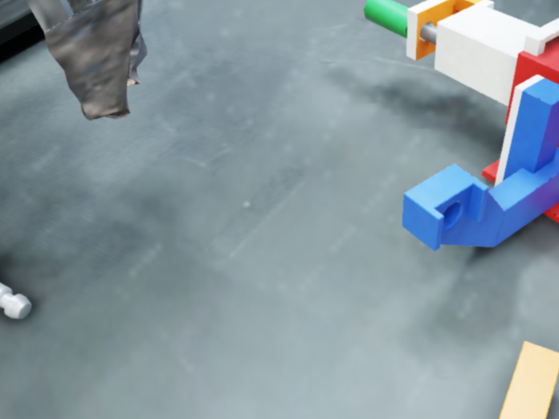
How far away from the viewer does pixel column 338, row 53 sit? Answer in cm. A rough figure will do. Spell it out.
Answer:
thirty-eight centimetres
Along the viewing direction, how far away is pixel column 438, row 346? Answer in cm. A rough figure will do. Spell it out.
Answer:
twenty-two centimetres
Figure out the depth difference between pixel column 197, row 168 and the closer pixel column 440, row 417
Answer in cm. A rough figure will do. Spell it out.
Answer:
twelve centimetres
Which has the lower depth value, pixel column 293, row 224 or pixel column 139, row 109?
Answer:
pixel column 293, row 224
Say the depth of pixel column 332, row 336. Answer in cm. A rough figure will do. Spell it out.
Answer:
twenty-two centimetres
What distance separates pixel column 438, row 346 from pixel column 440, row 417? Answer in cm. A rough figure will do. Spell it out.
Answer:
three centimetres
